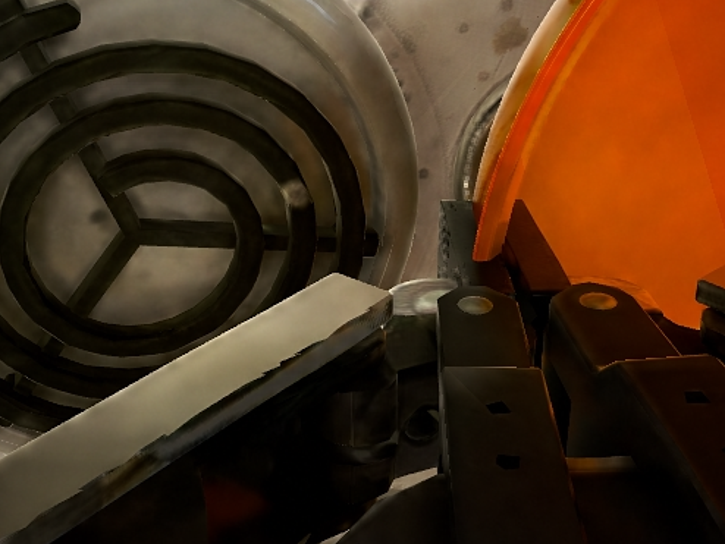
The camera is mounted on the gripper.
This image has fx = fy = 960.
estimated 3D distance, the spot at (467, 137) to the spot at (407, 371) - 4.7 in
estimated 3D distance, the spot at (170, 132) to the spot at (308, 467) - 4.1 in
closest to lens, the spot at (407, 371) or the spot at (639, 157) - the spot at (407, 371)
